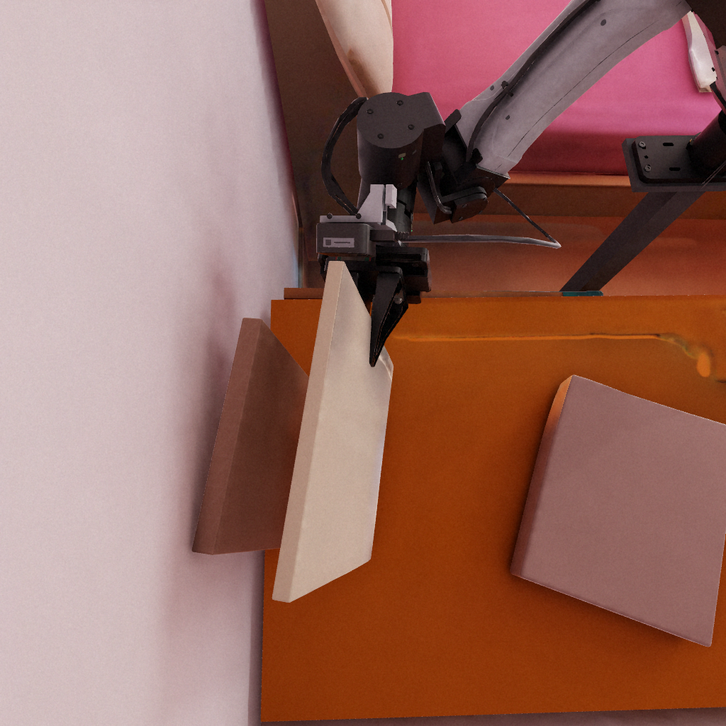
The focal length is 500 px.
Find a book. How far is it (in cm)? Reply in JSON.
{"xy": [339, 473], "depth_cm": 37.3}
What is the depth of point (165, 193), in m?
0.33
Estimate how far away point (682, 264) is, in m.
1.40
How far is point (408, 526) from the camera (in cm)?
59.3
